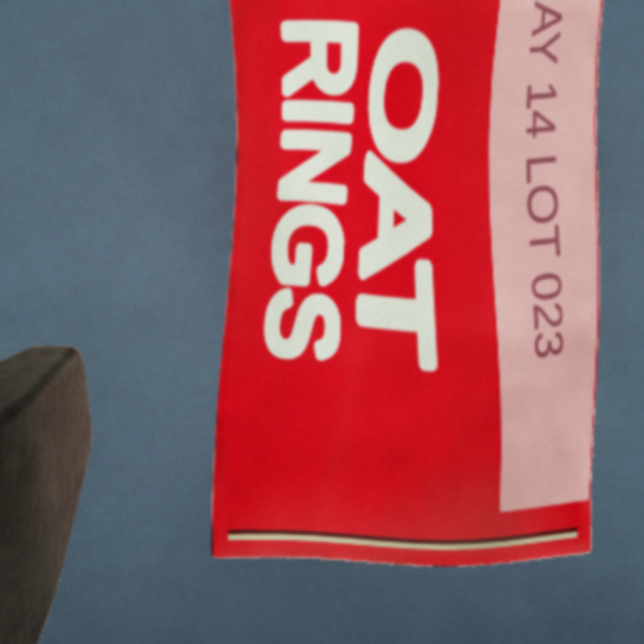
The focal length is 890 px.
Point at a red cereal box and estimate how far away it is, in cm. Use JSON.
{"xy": [396, 135], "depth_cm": 8.4}
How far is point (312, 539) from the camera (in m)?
0.089
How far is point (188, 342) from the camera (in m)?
0.213
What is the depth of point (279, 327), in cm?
8.7
